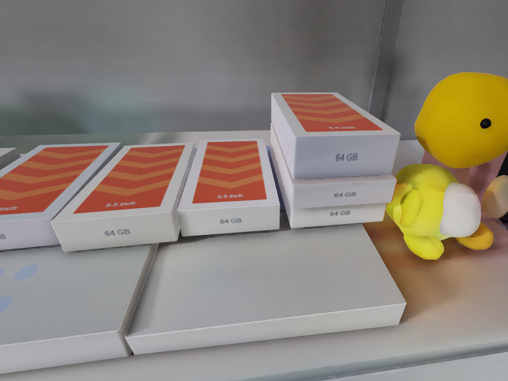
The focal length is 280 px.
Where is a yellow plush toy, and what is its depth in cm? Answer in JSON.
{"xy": [466, 118], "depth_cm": 18.6}
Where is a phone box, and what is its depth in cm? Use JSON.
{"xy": [125, 208], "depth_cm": 20.2}
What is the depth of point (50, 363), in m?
0.154
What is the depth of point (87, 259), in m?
0.193
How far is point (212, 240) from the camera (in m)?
0.220
